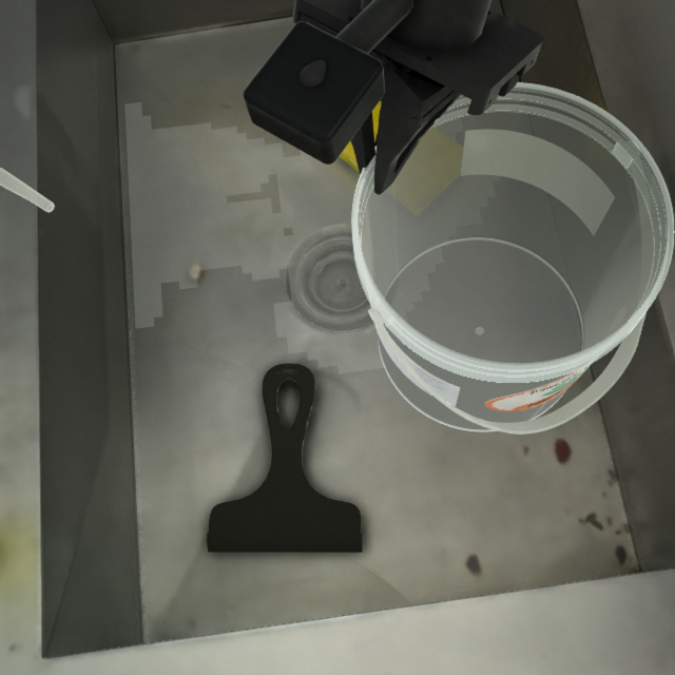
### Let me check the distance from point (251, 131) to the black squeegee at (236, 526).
384 mm

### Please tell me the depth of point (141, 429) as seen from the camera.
754 mm

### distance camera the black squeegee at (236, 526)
713 mm

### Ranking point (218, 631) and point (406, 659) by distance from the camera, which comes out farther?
point (218, 631)

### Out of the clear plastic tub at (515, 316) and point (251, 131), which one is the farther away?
point (251, 131)

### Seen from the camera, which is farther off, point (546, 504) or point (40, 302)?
point (546, 504)

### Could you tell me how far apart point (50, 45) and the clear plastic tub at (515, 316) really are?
420 mm

